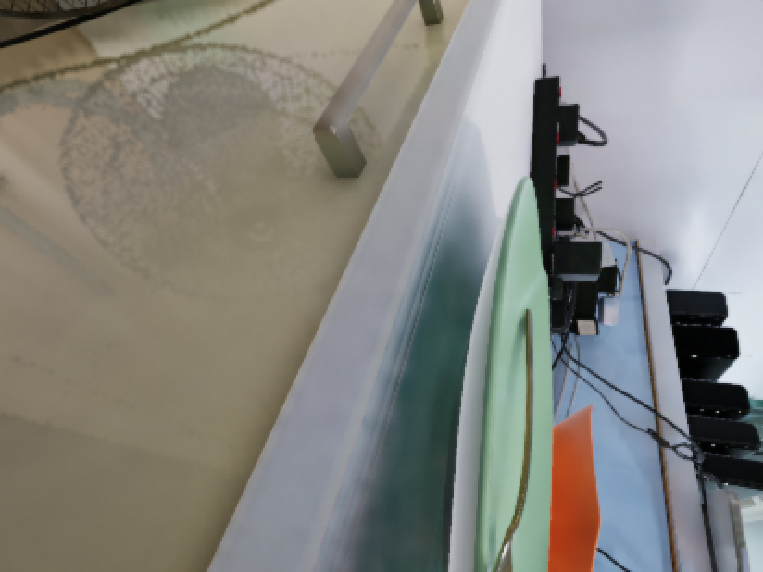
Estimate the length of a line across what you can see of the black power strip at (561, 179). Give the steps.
True size ≈ 24.9 cm
Edge pixels: (547, 77), (575, 281)
Size in the image = √((575 - 547)² + (281 - 77)²) = 206 px
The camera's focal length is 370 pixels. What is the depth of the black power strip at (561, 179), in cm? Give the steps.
Depth = focal length × true size / size in the image = 370 × 24.9 / 206 = 44.7 cm
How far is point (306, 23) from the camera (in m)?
0.329
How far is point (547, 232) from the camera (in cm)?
43.8
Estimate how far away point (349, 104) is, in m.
0.162
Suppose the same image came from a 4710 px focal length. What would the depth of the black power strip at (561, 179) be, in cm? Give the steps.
Depth = focal length × true size / size in the image = 4710 × 24.9 / 206 = 569.3 cm
